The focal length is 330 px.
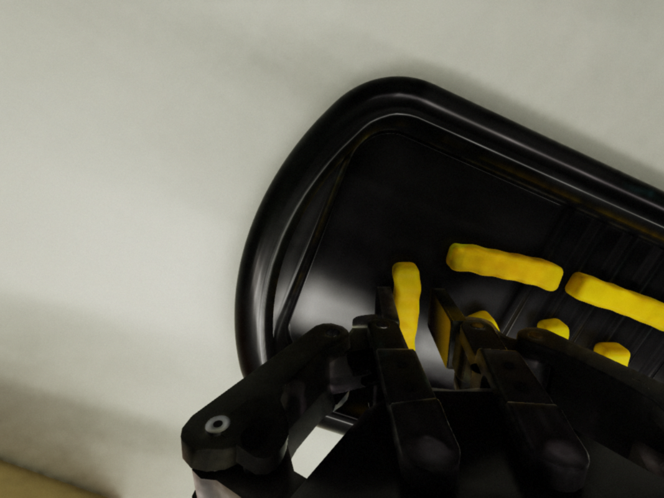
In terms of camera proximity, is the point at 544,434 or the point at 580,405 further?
the point at 580,405

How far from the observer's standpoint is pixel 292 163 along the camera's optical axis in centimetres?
12.3

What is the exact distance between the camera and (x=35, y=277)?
0.17m

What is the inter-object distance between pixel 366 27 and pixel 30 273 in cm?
19.7

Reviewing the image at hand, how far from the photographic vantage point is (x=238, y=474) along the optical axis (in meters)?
0.07

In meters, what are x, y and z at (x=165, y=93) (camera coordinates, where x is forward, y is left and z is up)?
(0.147, 0.070, 0.067)

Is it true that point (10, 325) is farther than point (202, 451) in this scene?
Yes

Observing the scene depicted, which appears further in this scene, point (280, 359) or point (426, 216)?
point (426, 216)

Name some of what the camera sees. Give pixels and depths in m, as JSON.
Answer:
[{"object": "yellow chip", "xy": [612, 293], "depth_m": 0.144}]

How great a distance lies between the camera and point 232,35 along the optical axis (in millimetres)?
139

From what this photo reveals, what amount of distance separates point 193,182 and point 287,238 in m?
0.06

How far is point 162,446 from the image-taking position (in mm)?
200

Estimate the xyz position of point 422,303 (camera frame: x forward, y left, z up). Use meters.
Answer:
(0.164, -0.047, -0.028)

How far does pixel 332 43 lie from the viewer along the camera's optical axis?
13.7 centimetres

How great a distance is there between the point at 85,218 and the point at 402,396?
0.17 meters

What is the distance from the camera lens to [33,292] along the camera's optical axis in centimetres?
17.7

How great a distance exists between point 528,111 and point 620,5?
5.1cm

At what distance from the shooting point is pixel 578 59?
13.2 centimetres
